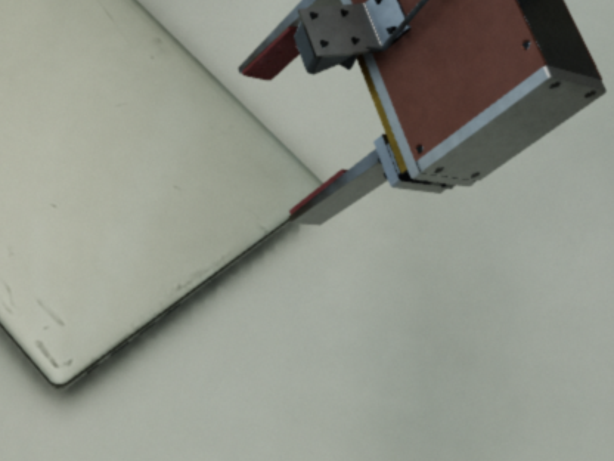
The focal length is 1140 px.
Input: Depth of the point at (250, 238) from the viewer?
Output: 796mm
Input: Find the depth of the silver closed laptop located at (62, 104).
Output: 821mm
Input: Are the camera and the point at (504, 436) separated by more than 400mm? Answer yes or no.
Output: yes
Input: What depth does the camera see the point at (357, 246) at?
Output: 830mm
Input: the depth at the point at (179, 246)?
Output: 782mm
